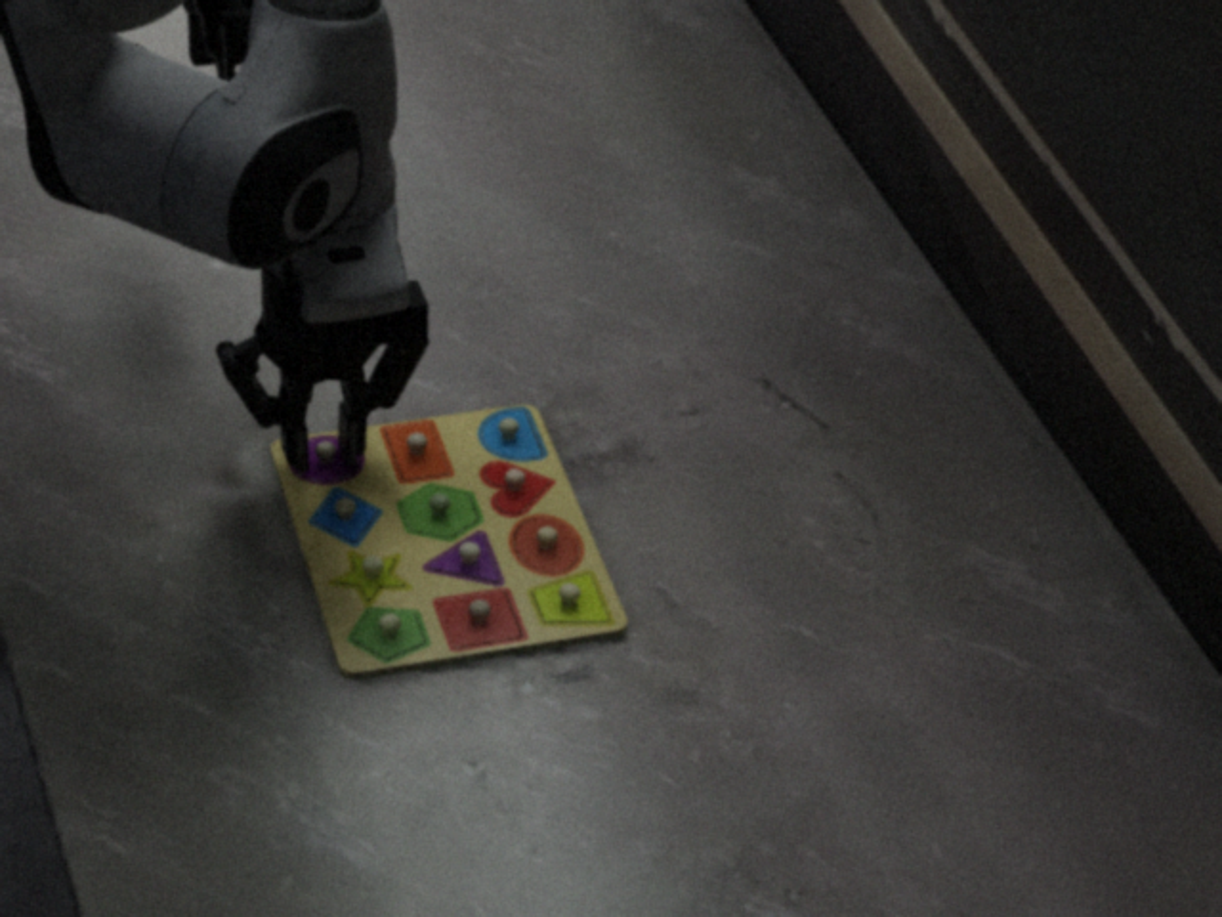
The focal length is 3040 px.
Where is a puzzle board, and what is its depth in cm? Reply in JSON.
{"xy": [457, 449], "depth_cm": 197.3}
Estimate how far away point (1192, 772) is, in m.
1.791
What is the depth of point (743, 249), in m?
2.172
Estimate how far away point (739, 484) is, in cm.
197.2
